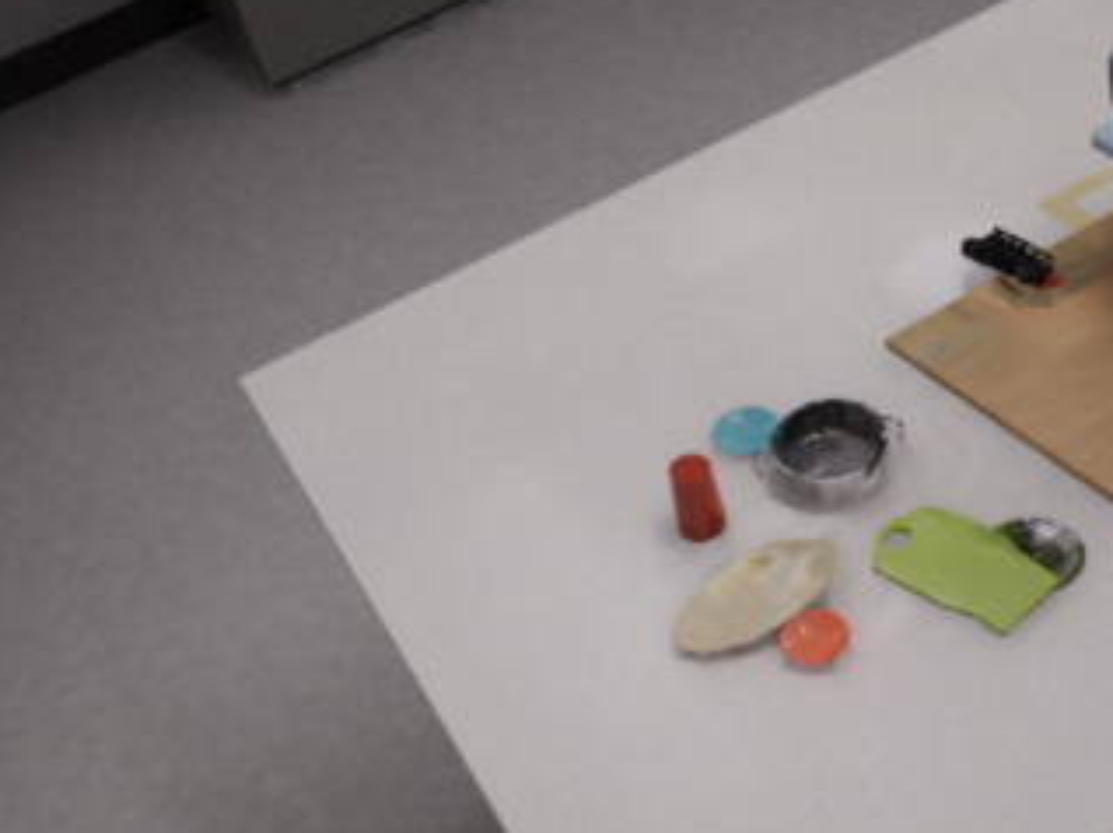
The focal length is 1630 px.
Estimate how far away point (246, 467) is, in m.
2.663
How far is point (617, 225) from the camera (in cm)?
163.8
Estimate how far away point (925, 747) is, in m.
1.181
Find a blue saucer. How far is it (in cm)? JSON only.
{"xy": [736, 428], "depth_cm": 142.3}
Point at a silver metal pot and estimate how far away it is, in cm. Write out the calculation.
Position in the image: (831, 460)
Edge pixels: (780, 423), (881, 474)
Size in the image = √((881 − 780)² + (474 − 423)²) = 113 px
Physical size ≈ 9.8 cm
Depth = focal length × physical size / size in the image = 1630 × 9.8 / 113 = 141.4 cm
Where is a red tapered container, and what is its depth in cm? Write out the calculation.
Position in the image: (694, 477)
Edge pixels: (692, 455), (704, 541)
Size in the image = √((704 − 692)² + (541 − 455)²) = 87 px
Physical size ≈ 7.4 cm
Depth = focal length × physical size / size in the image = 1630 × 7.4 / 87 = 138.6 cm
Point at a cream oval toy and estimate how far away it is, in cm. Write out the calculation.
Position in the image: (775, 572)
Edge pixels: (679, 644), (835, 544)
Size in the image = √((835 − 679)² + (644 − 544)²) = 185 px
Physical size ≈ 15.1 cm
Depth = focal length × physical size / size in the image = 1630 × 15.1 / 185 = 133.0 cm
